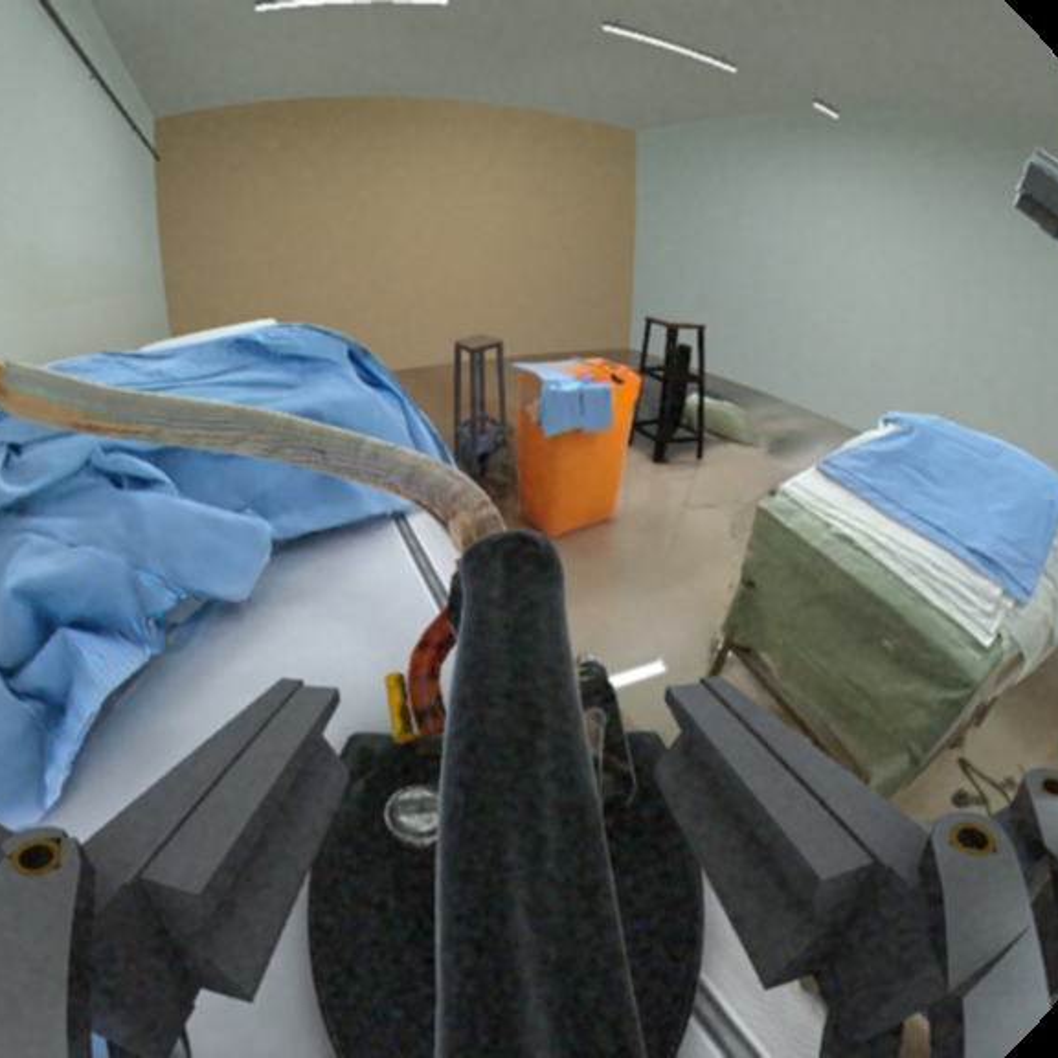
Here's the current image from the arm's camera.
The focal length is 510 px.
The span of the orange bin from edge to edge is 0.43 m.
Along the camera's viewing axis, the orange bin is 1.80 m out.
